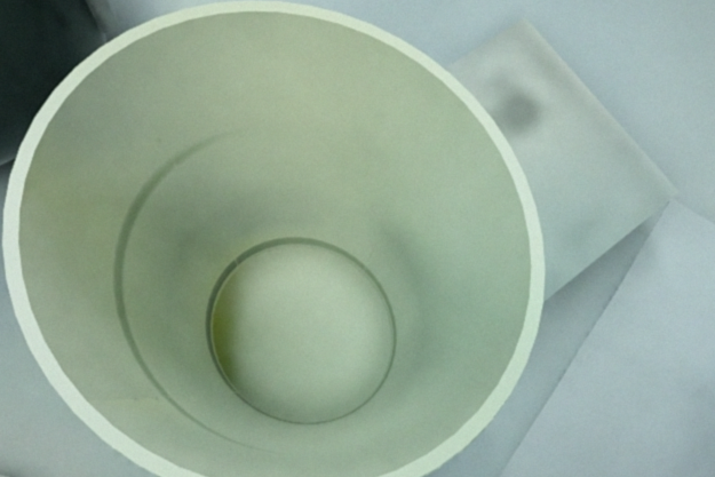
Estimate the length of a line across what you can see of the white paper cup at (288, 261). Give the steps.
Real size ≈ 7.1 cm
Edge pixels: (27, 131), (519, 377)
Apparent size = √((519 − 27)² + (377 − 131)²) = 550 px
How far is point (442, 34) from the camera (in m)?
0.210
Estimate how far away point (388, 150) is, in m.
0.103
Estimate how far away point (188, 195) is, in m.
0.112
